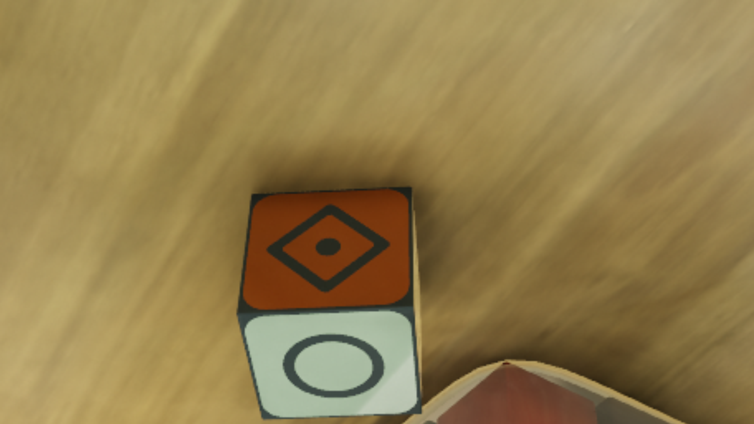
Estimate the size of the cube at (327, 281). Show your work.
Physical size: about 4.1 cm
Edge pixels: (324, 190), (332, 417)
Apparent size = sqrt((332 - 324)^2 + (417 - 190)^2) = 227 px
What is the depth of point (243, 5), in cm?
18.7
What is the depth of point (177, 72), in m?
0.196
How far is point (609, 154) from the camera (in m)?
0.208
